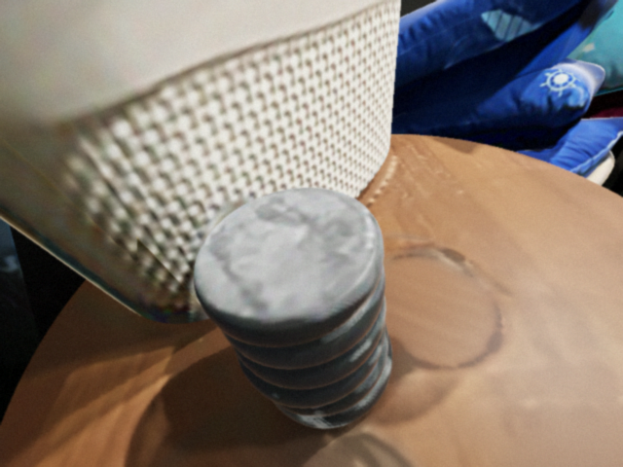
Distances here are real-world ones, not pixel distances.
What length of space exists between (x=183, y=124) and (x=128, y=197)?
0.144 ft

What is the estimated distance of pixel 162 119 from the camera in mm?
127

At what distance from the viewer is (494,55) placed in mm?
360

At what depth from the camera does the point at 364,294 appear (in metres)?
0.105

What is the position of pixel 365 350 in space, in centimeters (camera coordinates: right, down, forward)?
(2.3, 5.0, 12.4)

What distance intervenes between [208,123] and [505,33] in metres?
0.387

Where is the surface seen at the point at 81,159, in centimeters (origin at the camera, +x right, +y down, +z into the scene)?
(-9.7, -3.1, 12.2)

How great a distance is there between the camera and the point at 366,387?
145 mm

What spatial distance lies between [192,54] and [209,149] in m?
0.041

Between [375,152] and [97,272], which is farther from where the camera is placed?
[375,152]

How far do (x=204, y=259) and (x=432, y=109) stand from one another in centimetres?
42.3

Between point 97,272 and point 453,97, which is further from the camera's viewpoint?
point 453,97

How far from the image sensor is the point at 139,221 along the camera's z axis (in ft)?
0.490

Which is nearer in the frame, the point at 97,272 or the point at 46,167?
the point at 46,167

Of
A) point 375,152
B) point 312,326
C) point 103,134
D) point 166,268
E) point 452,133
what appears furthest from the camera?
point 452,133

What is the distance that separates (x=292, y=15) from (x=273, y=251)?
122mm

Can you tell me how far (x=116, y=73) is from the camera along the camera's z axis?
11.1cm

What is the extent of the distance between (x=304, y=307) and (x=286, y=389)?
5.6cm

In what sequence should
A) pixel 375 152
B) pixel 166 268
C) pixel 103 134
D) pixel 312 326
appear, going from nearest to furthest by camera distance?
1. pixel 312 326
2. pixel 103 134
3. pixel 166 268
4. pixel 375 152

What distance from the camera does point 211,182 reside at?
0.512 feet

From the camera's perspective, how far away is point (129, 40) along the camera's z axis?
108 mm

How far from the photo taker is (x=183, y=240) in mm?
167

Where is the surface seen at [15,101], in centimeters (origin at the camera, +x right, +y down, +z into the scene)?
(-10.5, -4.7, 10.3)
